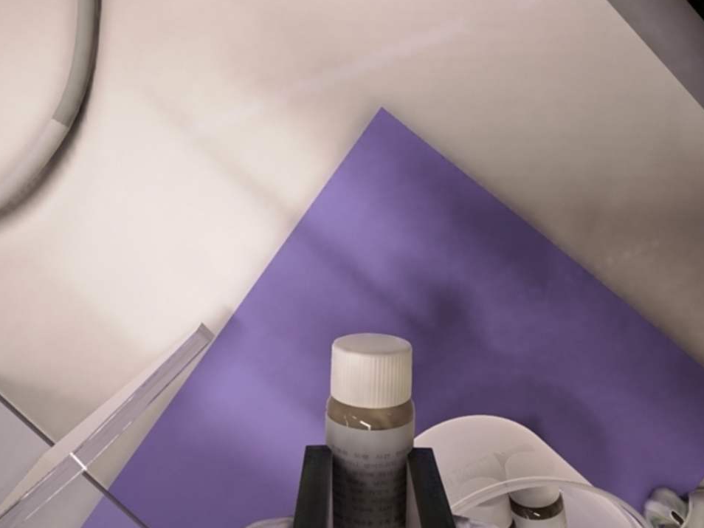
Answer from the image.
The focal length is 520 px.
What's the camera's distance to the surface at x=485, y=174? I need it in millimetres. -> Roughly 242mm.
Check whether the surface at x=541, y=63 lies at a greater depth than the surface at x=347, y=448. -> yes
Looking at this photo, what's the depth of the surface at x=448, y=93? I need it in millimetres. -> 234mm.
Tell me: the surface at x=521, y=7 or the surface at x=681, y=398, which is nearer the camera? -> It's the surface at x=521, y=7.
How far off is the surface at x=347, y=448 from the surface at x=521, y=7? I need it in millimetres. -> It comes to 206mm.
